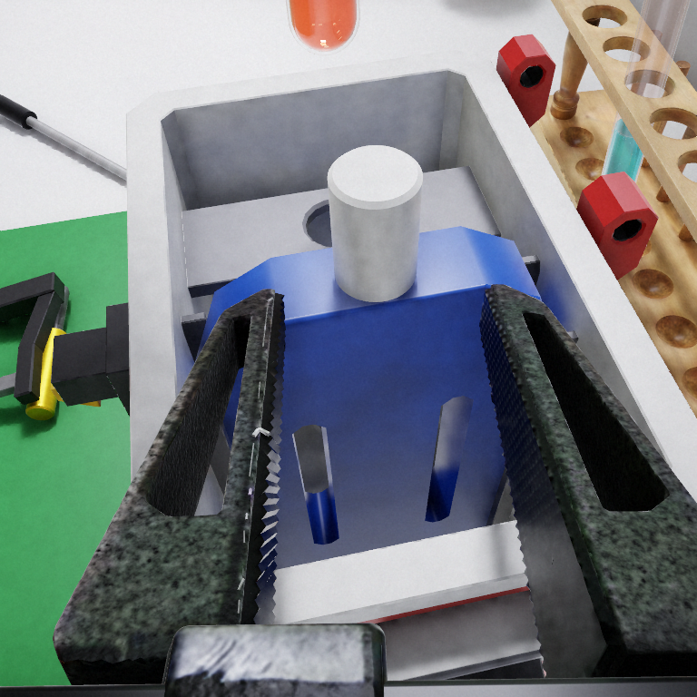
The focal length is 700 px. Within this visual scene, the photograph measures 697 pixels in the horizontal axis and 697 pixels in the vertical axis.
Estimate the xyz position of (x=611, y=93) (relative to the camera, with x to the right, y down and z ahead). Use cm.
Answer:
(12.0, -11.6, 31.7)

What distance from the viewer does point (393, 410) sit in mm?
182

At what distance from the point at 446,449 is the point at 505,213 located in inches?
3.20

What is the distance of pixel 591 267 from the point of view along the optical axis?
0.536 ft

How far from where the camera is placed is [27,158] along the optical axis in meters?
0.433

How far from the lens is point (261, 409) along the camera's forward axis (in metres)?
0.093

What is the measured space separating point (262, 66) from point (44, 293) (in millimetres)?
243

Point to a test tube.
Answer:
(652, 76)

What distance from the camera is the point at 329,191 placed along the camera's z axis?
130mm

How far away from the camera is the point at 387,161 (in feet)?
0.433

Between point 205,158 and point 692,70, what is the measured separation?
40.1 cm

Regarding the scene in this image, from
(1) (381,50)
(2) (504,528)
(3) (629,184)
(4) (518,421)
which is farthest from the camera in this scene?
(1) (381,50)

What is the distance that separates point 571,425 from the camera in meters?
0.107

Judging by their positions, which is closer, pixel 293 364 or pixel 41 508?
pixel 293 364

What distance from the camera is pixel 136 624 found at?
6.5cm

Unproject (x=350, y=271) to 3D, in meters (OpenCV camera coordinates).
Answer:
(0.000, -0.016, 0.141)

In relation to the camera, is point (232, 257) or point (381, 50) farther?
point (381, 50)

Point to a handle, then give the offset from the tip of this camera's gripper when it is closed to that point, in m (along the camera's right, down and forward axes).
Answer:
(40, 289), offset (-0.154, -0.021, 0.210)

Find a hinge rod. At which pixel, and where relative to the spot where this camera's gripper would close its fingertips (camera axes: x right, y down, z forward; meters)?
(15, 110), offset (-0.218, -0.144, 0.318)
